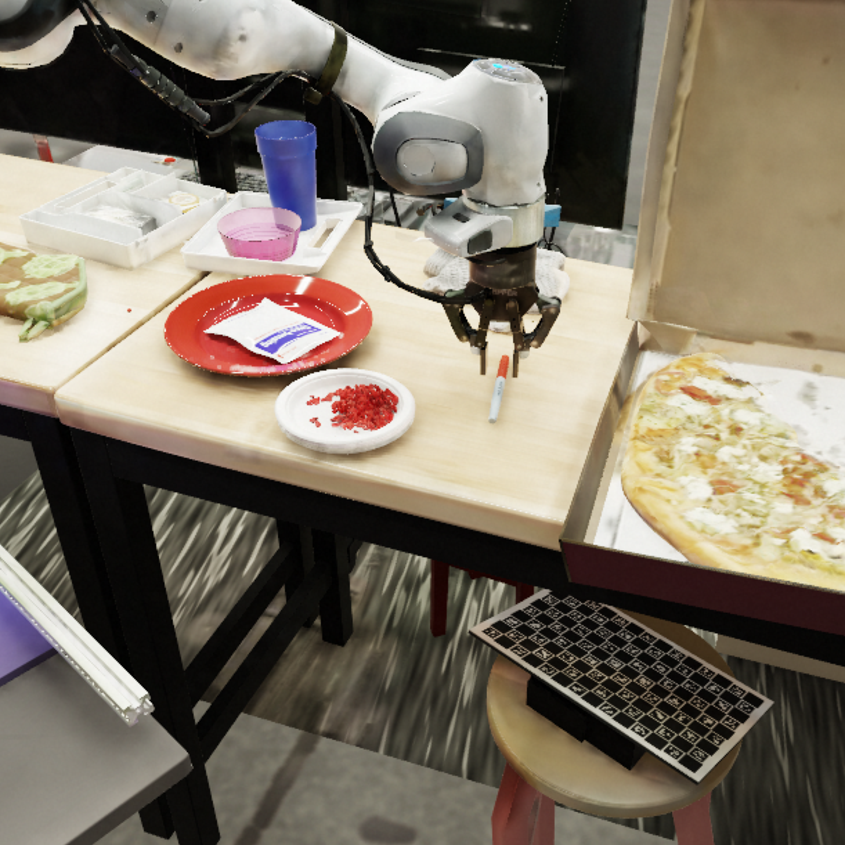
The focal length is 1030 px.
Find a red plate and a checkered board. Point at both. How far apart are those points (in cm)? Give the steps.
Red plate: at (191, 347), depth ~ 125.8 cm
Checkered board: at (679, 721), depth ~ 117.9 cm
Gap across the image ~ 73.1 cm
Depth gap = 125.8 - 117.9 = 7.9 cm
Straight-line distance = sqrt(gap across the image**2 + depth gap**2) = sqrt(73.1**2 + 7.9**2) = 73.5 cm
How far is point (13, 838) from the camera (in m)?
0.895
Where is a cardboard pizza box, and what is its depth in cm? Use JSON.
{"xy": [798, 209], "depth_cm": 126.3}
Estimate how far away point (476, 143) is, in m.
1.012
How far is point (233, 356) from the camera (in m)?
1.275
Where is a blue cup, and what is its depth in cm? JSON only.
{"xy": [296, 140], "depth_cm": 148.1}
